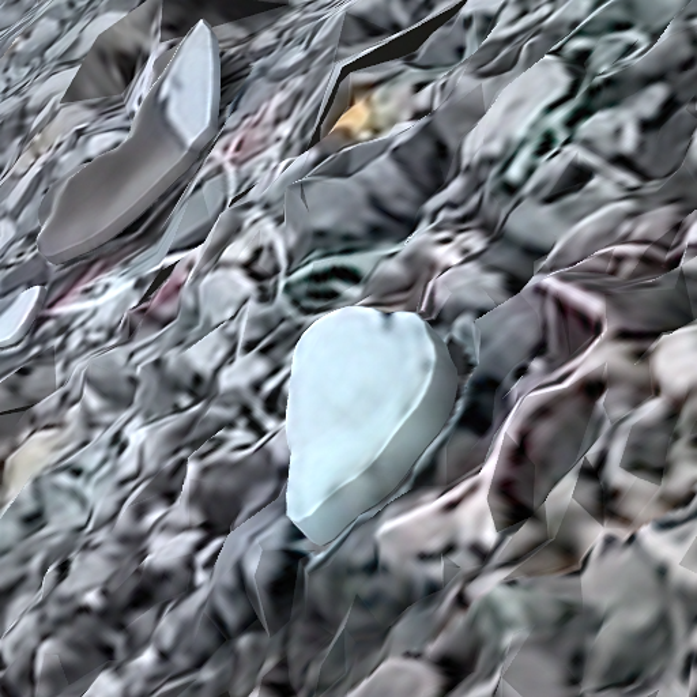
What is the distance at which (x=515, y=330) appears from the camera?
1.316 ft

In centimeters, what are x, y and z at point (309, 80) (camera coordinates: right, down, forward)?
(-1.2, -8.1, 57.5)

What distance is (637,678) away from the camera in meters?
0.325

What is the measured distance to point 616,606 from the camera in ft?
1.097

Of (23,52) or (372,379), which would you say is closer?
(372,379)

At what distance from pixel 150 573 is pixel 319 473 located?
0.179ft

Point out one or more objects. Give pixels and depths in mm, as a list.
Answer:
- pale blue fragment [360, 434]: 403 mm

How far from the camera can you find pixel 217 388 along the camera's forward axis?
1.545ft

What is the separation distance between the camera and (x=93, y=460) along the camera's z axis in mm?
486

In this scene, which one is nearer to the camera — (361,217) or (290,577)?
(290,577)

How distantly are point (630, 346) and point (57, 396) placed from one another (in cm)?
20.2

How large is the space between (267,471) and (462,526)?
0.078 metres

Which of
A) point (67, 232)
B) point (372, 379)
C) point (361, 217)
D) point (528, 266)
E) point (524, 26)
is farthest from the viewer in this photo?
point (67, 232)

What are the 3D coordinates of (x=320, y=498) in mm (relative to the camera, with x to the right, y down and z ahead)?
(-6, 31, 391)

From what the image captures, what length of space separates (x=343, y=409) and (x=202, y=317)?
0.109 meters

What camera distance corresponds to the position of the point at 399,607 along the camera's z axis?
1.221 feet

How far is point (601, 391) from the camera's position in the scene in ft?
1.239

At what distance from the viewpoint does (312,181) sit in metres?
0.490
